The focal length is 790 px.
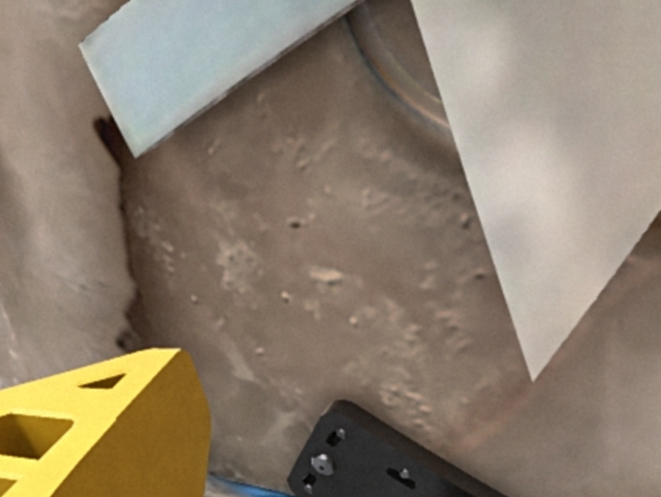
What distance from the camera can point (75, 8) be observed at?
0.334 metres

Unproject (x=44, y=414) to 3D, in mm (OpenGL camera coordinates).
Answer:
(-31, -18, -81)

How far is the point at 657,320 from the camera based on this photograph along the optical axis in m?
0.270

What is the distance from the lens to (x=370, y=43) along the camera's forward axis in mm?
275

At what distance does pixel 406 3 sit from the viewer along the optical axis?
0.859 feet

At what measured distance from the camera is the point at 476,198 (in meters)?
0.201

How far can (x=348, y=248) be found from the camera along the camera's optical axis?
1.045 ft

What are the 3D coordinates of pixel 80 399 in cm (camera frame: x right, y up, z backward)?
(-2.8, -1.7, -8.4)

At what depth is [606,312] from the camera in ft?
0.910

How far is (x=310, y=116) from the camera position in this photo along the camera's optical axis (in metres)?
0.300

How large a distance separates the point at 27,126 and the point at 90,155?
45 millimetres

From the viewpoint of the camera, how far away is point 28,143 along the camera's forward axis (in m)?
0.385

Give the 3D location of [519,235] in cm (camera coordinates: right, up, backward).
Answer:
(4.8, 0.3, -19.9)
